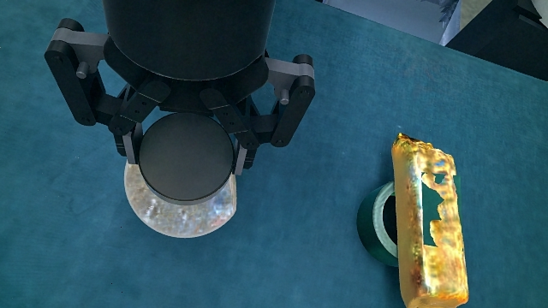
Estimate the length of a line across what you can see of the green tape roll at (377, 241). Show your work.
Real span ≈ 8.3 cm
Edges: (374, 190), (378, 260)
Apparent span = √((378 − 374)² + (260 − 190)²) = 70 px
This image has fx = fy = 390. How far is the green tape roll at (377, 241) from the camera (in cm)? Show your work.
Depth = focal length × real span / apparent span = 390 × 8.3 / 70 = 46.2 cm
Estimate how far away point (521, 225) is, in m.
0.521
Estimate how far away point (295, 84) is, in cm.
21.0
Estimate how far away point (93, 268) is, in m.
0.401
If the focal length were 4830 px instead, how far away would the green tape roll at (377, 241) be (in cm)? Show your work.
Depth = focal length × real span / apparent span = 4830 × 8.3 / 70 = 572.7 cm
